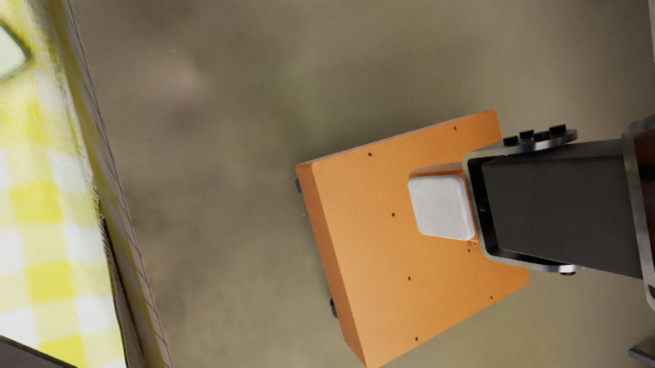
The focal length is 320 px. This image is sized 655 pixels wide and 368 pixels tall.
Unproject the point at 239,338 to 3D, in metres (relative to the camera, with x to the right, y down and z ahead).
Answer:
(-0.287, 0.504, 1.050)

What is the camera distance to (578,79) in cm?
158.4

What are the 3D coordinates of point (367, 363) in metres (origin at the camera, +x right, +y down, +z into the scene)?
(0.105, 0.476, 0.855)

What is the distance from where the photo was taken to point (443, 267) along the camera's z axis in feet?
3.06

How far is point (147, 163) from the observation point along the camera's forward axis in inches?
37.16

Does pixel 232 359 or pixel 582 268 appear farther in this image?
pixel 232 359

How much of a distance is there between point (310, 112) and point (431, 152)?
43.6 cm

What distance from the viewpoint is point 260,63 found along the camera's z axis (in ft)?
3.44

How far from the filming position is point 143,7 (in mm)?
928

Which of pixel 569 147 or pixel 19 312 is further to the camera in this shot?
pixel 19 312

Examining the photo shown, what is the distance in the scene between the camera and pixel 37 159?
26.2 cm

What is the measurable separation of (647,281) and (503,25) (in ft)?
5.48

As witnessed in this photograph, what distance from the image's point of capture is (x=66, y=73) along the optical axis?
28.7 centimetres

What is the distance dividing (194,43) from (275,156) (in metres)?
0.42

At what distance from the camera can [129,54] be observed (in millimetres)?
919

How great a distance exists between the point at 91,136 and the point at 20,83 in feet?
0.22

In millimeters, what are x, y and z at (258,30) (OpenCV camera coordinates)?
(-222, -498, 1043)

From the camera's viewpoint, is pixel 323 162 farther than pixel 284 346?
No

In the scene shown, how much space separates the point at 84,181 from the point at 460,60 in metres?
1.39

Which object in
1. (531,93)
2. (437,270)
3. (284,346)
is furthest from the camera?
(531,93)

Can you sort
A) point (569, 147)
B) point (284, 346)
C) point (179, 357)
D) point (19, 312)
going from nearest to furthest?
point (569, 147) < point (19, 312) < point (179, 357) < point (284, 346)

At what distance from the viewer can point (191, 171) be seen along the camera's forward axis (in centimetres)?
98.6

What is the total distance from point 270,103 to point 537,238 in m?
1.04
